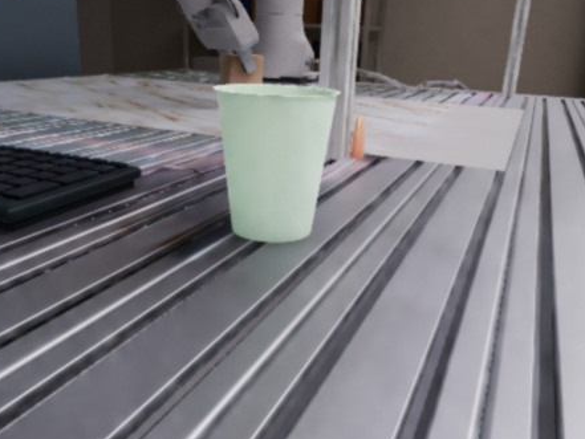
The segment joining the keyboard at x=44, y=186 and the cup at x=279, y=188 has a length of six inches.
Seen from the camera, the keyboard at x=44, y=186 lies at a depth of fourteen inches.
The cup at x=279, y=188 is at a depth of thirteen inches.
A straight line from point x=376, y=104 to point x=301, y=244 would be thirty-one inches long.
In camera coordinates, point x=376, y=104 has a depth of forty-two inches.
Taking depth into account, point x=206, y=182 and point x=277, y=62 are thirty-four inches apart.
